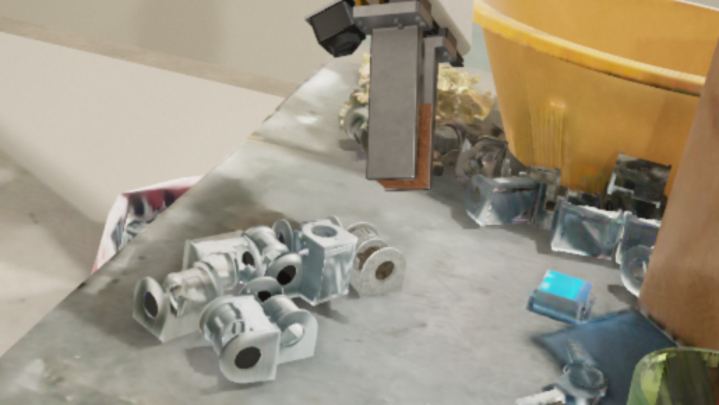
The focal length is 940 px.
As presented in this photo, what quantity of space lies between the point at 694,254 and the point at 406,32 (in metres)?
0.211

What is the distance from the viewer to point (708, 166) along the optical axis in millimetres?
538

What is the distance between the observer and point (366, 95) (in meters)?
0.850

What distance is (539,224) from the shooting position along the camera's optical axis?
27.04 inches

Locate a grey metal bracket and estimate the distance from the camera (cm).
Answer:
(510, 200), 67.6 cm

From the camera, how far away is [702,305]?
0.544 m

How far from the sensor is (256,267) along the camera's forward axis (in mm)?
530

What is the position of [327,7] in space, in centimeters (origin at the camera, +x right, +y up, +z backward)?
(-1.8, 11.0, -52.9)

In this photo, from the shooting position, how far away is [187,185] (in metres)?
1.021

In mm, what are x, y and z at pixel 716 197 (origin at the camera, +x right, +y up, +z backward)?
(199, 3, -533)

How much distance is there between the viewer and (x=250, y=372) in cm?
45.4

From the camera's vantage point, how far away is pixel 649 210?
0.698m

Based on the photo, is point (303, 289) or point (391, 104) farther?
point (303, 289)

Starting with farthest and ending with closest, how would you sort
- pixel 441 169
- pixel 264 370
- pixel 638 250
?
pixel 441 169, pixel 638 250, pixel 264 370

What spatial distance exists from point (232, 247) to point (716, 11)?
0.615 meters

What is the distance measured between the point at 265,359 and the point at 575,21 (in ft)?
1.973

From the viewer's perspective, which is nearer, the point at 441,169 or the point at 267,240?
the point at 267,240

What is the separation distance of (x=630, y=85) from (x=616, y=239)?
4.44 inches
